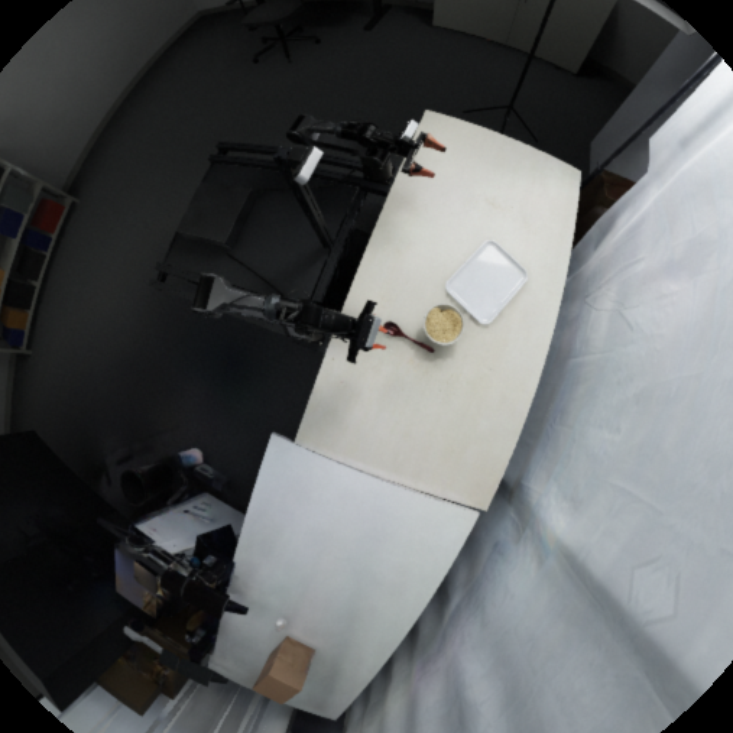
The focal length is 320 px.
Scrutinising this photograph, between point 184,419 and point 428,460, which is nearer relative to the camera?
point 428,460

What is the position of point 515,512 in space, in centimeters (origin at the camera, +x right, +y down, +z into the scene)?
(51.7, 50.8, 96.6)

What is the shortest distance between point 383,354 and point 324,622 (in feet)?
3.56

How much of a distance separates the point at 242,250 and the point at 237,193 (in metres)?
0.23

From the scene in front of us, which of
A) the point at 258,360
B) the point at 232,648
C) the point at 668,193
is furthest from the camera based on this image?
the point at 258,360

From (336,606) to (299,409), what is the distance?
1073 mm

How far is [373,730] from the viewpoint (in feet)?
2.78

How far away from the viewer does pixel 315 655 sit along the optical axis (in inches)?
39.71

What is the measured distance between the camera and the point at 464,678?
0.62 meters

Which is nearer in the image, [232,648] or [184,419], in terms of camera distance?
[232,648]

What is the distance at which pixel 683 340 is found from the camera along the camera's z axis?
1.511ft

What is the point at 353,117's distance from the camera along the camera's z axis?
181.2cm

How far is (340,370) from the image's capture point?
1.02 meters

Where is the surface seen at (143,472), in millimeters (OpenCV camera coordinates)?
(-1379, 654, 1604)

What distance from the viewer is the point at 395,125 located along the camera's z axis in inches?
70.38

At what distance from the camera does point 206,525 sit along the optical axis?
145.8 centimetres

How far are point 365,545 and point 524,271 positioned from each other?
1.08 m
